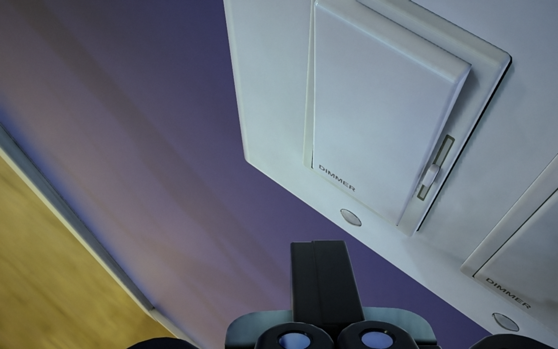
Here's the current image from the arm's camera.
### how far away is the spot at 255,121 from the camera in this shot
Looks like 0.152 meters.

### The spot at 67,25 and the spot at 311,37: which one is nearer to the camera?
It's the spot at 311,37.

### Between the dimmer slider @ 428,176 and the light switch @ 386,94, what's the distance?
That's roughly 0.021 meters.

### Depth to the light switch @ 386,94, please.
About 0.095 meters.

